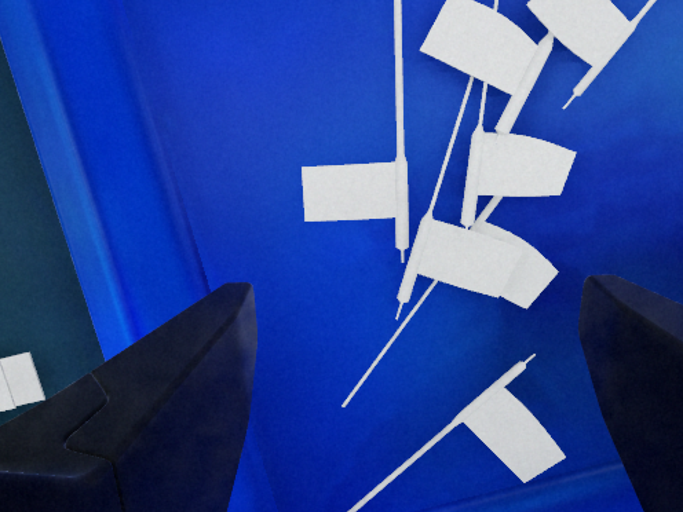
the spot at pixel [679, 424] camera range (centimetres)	8.2
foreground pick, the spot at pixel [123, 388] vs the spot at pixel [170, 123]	spot at pixel [123, 388]
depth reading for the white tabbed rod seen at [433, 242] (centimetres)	20.5
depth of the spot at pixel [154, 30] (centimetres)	20.3
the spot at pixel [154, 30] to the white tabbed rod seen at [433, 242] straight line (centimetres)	9.8
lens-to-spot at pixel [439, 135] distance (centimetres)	20.5
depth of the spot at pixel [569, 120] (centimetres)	20.4
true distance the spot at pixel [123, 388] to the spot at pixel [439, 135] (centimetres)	14.9
